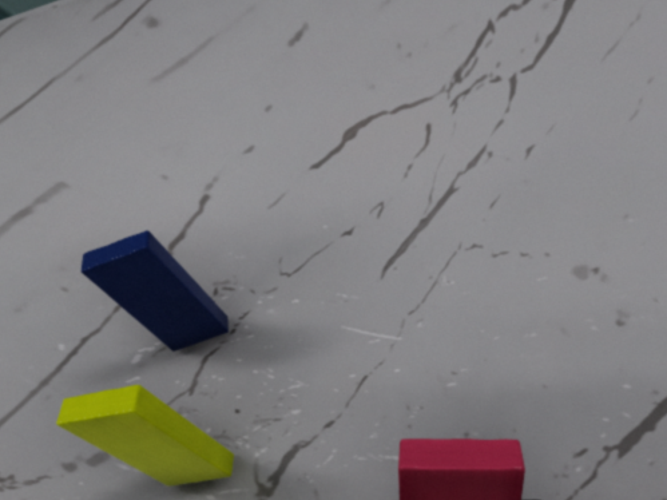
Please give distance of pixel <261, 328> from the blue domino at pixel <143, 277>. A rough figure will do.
4 centimeters or so.
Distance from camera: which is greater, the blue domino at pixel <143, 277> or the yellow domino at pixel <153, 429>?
That would be the blue domino.
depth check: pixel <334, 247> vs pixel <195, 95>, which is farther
It would be pixel <195, 95>.
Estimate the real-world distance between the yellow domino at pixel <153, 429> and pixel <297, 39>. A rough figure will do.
Approximately 21 centimeters.
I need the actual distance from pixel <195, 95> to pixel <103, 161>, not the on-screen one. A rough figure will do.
Straight line: 5 centimeters.
